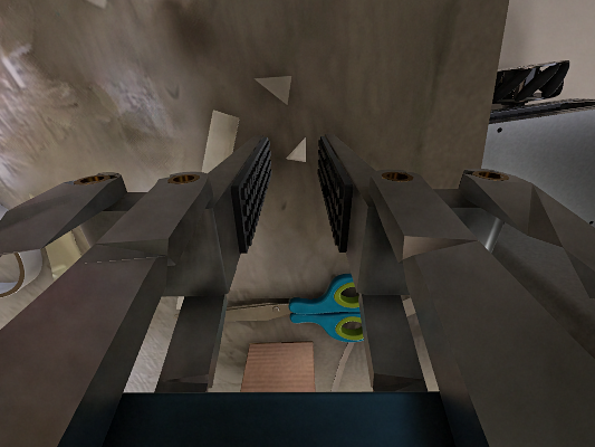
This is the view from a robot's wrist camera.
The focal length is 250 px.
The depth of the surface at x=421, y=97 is 5.1 inches.
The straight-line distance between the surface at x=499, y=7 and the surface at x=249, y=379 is 10.2 inches.
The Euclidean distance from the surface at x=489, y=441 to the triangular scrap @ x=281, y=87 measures 5.4 inches.
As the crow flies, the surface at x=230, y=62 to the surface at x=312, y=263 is 5.0 inches.
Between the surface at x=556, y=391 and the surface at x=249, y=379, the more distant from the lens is the surface at x=249, y=379.
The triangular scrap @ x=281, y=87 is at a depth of 4.9 inches.
